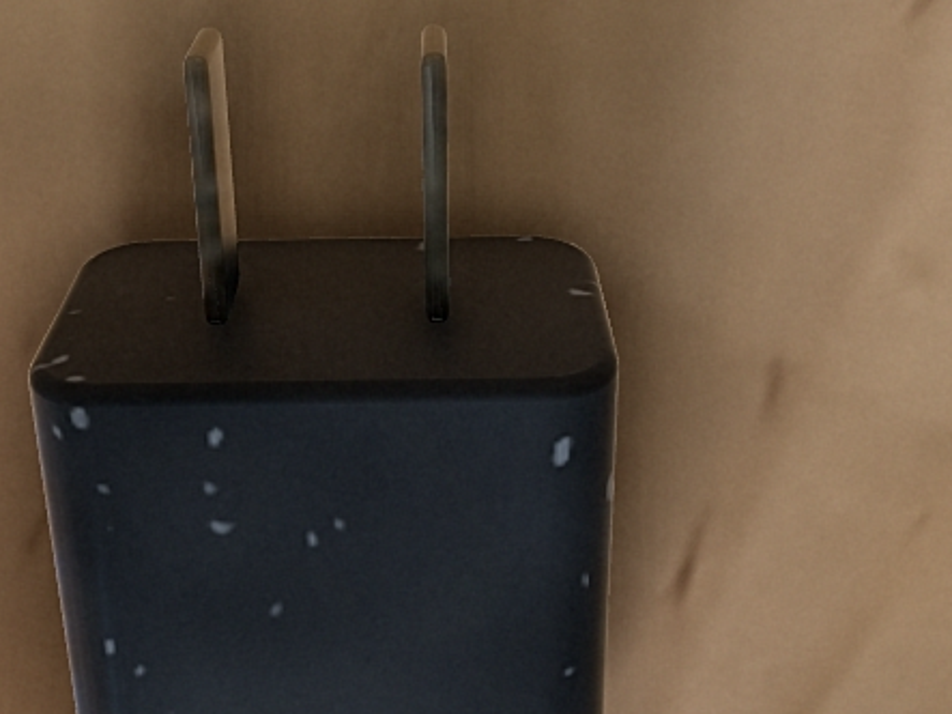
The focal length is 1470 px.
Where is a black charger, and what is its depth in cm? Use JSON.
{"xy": [301, 592], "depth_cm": 8.3}
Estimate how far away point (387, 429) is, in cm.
7.8
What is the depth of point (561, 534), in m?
0.08
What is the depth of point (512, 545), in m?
0.08
